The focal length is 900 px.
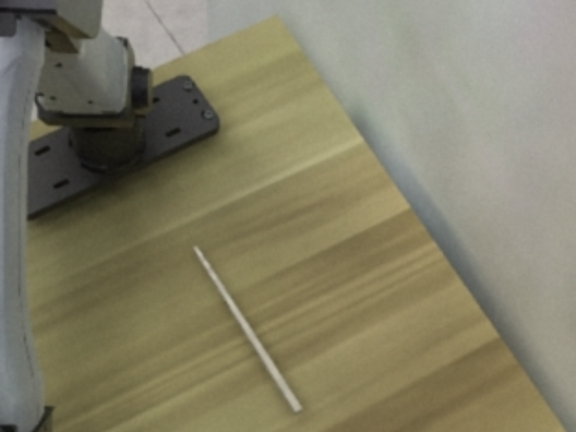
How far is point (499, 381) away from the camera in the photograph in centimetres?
73.6

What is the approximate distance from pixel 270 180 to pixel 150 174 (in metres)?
0.109

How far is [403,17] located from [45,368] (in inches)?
15.54

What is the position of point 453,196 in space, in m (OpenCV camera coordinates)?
(0.134, -0.016, 0.745)

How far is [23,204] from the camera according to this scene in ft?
1.319

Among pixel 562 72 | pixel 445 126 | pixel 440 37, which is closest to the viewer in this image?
pixel 562 72

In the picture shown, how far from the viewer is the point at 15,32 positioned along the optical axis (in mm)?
362

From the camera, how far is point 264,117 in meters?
0.853

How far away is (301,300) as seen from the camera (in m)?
0.761

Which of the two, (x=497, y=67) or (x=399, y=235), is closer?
(x=497, y=67)

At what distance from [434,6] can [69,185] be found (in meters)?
0.344

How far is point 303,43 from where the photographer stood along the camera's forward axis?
2.951ft

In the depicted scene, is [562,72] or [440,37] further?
[440,37]

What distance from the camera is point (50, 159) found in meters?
0.792

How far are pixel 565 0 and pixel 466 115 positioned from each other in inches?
6.12

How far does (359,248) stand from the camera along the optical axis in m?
0.789

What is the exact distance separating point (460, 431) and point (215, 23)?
0.607 meters

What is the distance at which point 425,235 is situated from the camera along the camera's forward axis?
79.9 centimetres

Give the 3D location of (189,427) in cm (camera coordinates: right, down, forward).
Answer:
(-7.7, 16.5, 70.0)

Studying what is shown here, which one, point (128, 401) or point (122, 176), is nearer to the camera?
point (128, 401)

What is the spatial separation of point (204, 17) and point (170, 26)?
7.3 cm

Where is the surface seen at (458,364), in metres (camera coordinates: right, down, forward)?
(0.138, 0.121, 0.741)

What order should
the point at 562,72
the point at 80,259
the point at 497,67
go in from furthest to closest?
the point at 80,259 → the point at 497,67 → the point at 562,72
